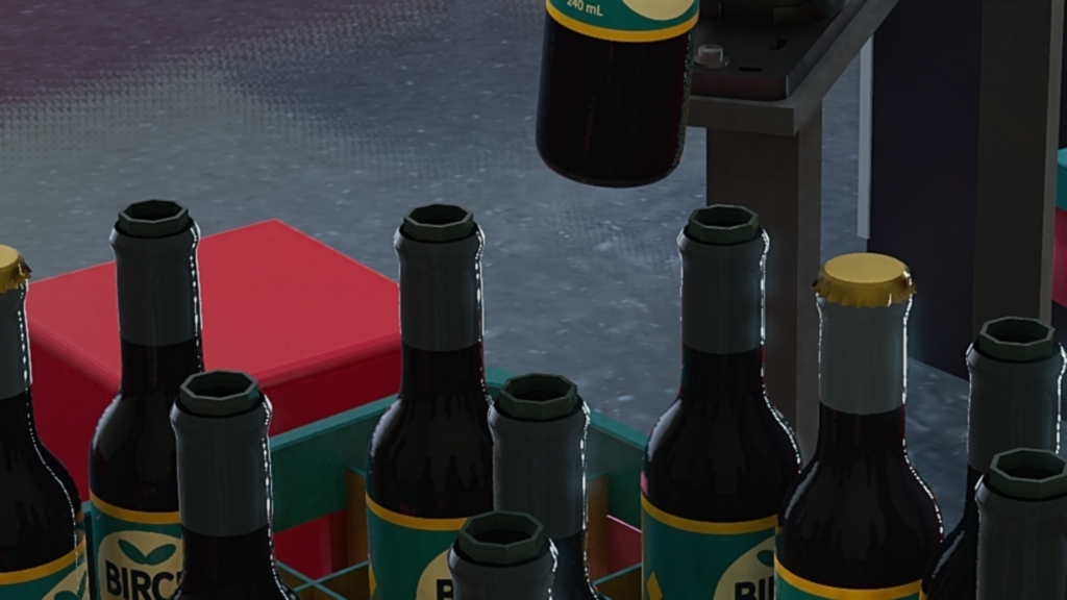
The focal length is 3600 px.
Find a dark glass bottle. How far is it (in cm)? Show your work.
Location: (590, 124)
Edge pixels: (539, 84), (689, 97)
Size in pixels = sqrt((689 - 539)^2 + (97 - 84)^2) = 151 px
Physical size: about 5.2 cm
Depth = focal length * physical size / size in pixels = 3600 * 5.2 / 151 = 124.0 cm
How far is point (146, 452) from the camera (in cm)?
113.9
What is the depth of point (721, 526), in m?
1.129
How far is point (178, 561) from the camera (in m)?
1.150
